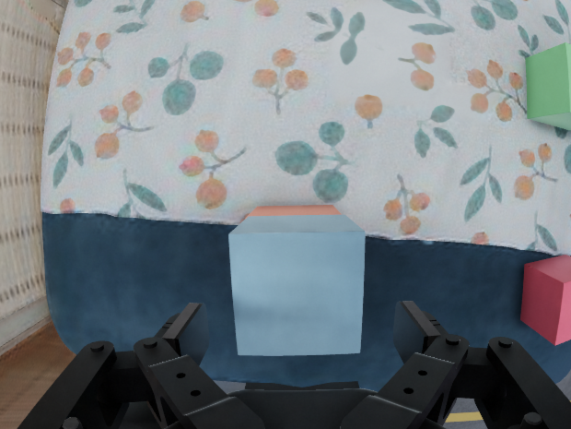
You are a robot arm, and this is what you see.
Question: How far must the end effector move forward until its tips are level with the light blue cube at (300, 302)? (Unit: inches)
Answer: 0.9 in.

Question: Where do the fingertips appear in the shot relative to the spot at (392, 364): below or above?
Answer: Above.

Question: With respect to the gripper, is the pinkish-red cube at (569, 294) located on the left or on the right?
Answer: Right.

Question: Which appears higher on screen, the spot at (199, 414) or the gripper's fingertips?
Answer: The gripper's fingertips.

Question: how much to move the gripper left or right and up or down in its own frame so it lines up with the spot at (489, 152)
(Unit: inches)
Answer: 7.5 in to the right / 3.6 in up.

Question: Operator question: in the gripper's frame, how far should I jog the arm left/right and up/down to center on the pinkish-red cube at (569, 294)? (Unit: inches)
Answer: 10.4 in to the right / 1.5 in down.

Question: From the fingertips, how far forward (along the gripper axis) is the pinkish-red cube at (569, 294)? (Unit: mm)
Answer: 94 mm.

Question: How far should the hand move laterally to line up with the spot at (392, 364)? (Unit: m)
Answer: 0.101 m to the right.

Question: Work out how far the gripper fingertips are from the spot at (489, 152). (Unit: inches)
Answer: 10.6 in.

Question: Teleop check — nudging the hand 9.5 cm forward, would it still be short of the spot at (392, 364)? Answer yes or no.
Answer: Yes.

